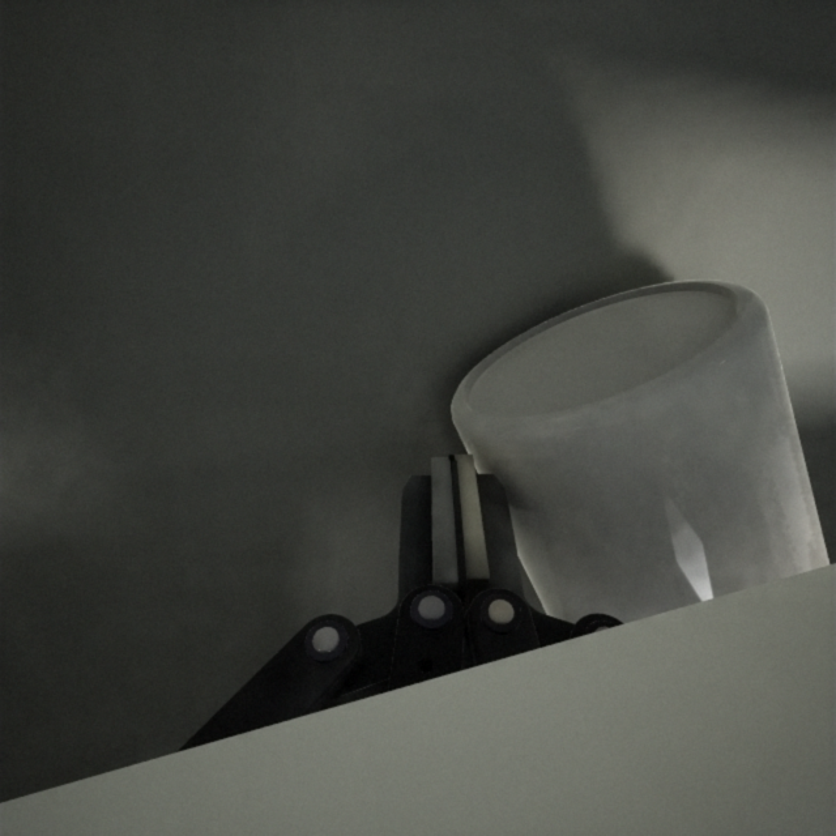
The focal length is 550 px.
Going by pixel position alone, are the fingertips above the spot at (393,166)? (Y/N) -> N
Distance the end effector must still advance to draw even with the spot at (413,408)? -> 0.036 meters
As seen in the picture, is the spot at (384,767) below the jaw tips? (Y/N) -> Y
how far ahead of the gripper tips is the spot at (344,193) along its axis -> 0.061 meters
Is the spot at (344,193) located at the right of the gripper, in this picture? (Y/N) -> N
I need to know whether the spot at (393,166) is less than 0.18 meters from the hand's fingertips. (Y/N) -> Y
